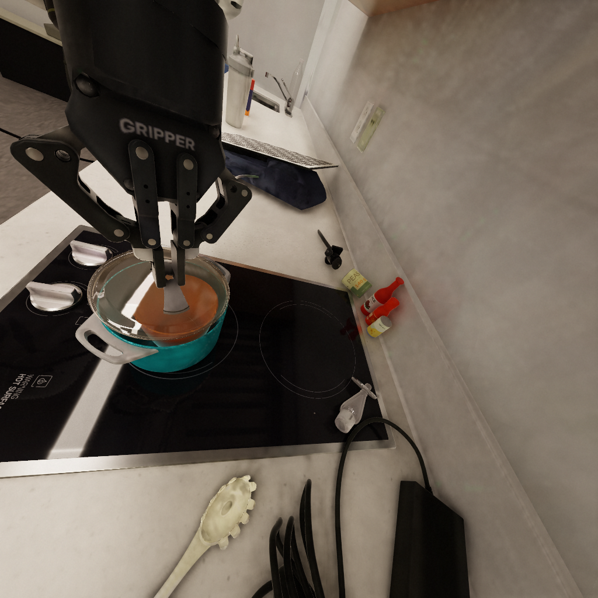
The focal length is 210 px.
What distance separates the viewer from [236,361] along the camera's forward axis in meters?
0.281

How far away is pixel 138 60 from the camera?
9.3cm

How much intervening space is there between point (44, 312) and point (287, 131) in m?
1.372

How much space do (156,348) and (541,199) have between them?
0.462 metres

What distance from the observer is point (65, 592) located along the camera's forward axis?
0.144 metres

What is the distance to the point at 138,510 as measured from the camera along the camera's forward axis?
0.178 meters

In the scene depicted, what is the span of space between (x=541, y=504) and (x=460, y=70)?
0.680 m

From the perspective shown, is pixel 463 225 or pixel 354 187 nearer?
pixel 463 225

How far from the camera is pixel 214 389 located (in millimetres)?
251

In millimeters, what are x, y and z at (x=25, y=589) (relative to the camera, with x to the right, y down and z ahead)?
(-186, 197, 140)

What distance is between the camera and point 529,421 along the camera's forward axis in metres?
0.229

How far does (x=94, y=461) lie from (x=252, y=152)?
0.655 metres

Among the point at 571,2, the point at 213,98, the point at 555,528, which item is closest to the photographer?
the point at 213,98

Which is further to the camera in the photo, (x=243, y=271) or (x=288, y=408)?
(x=243, y=271)

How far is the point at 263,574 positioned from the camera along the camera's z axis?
183mm

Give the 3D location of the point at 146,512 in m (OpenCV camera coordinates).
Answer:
(-0.133, 0.185, 0.179)

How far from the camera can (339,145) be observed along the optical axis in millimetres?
893

